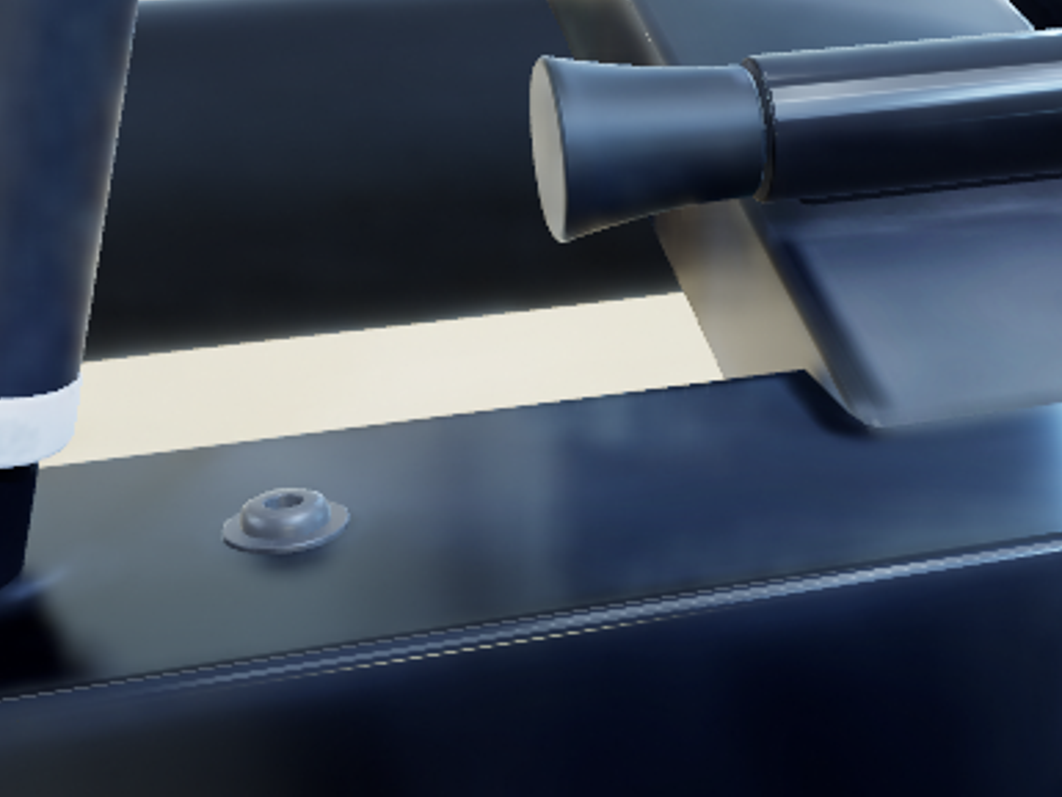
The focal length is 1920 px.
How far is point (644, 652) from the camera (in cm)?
23.4
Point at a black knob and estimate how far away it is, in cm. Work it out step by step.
Position in the image: (699, 155)
Edges: (532, 150), (763, 131)
Apparent size = √((763 − 532)² + (150 − 131)²) = 232 px
Actual size ≈ 4.1 cm
Depth = focal length × actual size ÷ apparent size = 1920 × 4.1 ÷ 232 = 33.9 cm
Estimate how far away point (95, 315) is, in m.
0.76
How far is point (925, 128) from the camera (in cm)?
32.4
